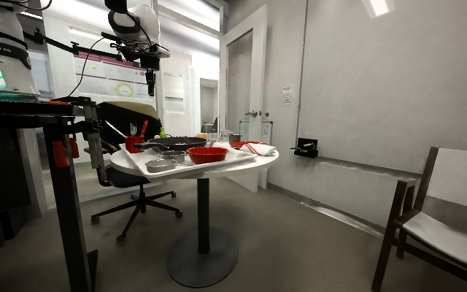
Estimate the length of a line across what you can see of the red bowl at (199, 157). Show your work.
Physical size ≈ 13.9 cm
Edges: (189, 156), (228, 152)
Size in the image = √((228 − 189)² + (156 − 152)²) = 39 px
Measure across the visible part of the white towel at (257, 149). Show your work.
Physical size ≈ 18.4 cm
Edges: (241, 147), (276, 152)
Size in the image = √((276 − 241)² + (152 − 147)²) = 35 px
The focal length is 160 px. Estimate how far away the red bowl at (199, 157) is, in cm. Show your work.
Depth = focal length × physical size / size in the image = 160 × 13.9 / 39 = 57.0 cm
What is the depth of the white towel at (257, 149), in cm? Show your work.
Depth = focal length × physical size / size in the image = 160 × 18.4 / 35 = 84.1 cm
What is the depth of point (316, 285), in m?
0.887
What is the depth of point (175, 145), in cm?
72.1
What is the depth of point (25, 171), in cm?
118.0
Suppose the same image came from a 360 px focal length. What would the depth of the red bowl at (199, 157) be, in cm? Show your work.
Depth = focal length × physical size / size in the image = 360 × 13.9 / 39 = 128.3 cm
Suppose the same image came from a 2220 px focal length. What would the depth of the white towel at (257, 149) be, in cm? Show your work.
Depth = focal length × physical size / size in the image = 2220 × 18.4 / 35 = 1167.1 cm
